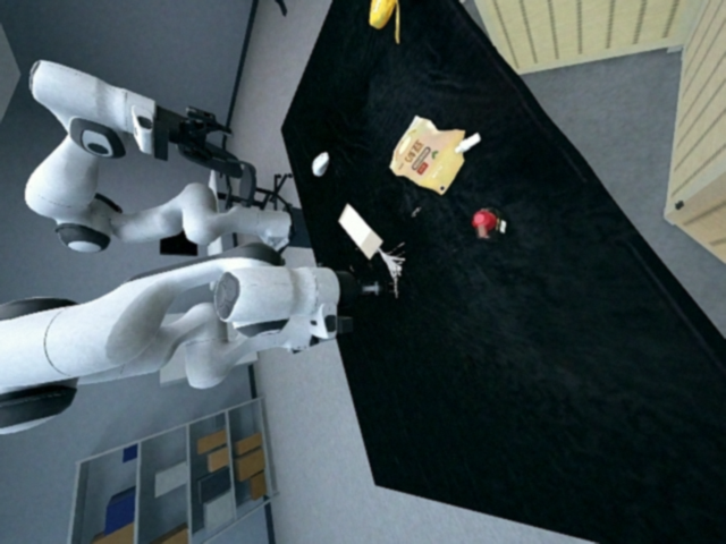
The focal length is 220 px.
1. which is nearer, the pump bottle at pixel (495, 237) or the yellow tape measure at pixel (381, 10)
pump bottle
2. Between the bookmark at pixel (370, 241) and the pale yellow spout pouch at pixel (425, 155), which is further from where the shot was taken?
bookmark
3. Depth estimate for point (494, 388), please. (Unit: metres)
0.406
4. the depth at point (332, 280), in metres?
0.393
